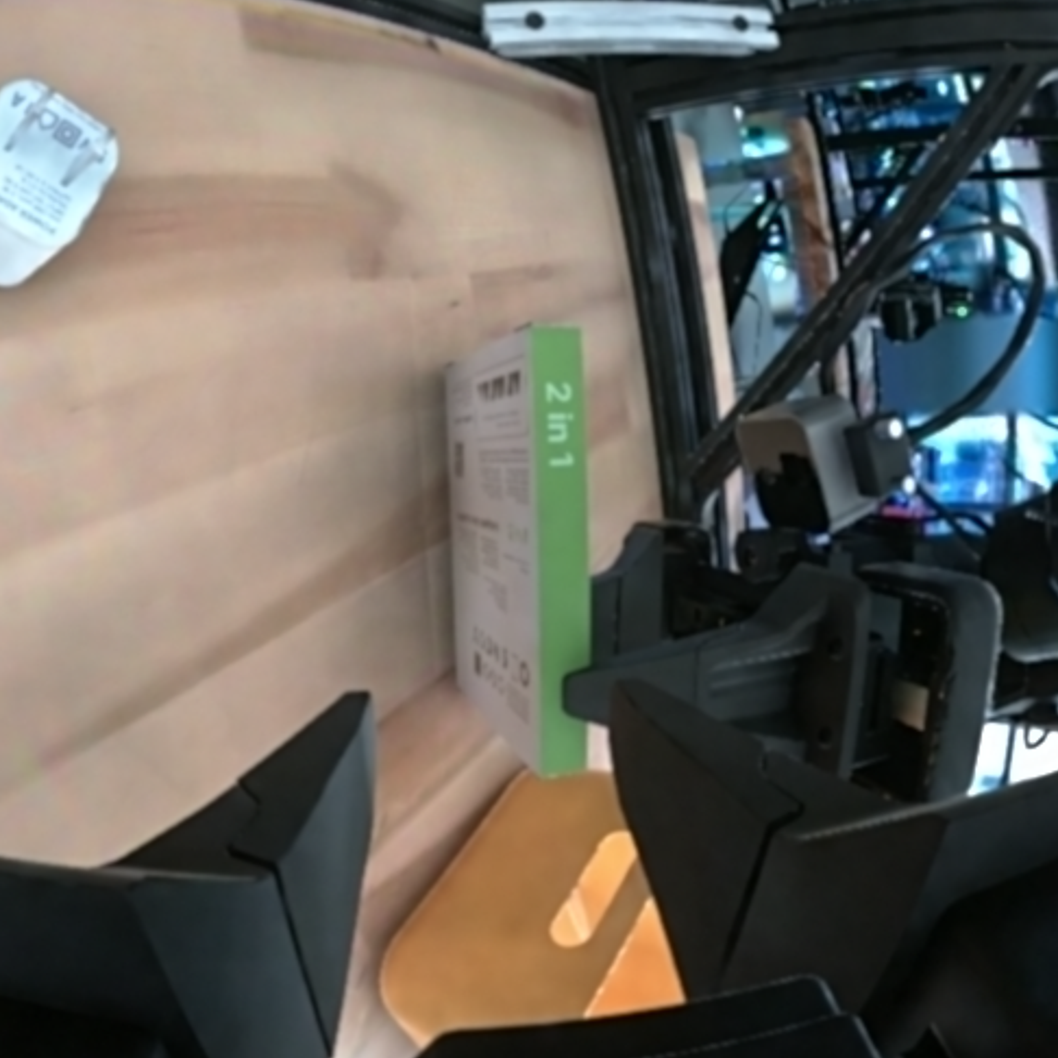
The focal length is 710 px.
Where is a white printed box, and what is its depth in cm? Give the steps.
Position in the image: (495, 443)
Endpoints: (512, 333), (530, 770)
Apparent size = sqrt((530 - 512)**2 + (770 - 333)**2) = 437 px
Physical size ~ 11.3 cm
Depth = focal length * physical size / apparent size = 710 * 11.3 / 437 = 18.4 cm
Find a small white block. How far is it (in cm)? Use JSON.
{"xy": [70, 155], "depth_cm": 10.3}
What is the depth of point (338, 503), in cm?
20.3
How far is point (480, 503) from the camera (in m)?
0.210
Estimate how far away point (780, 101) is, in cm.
115.7
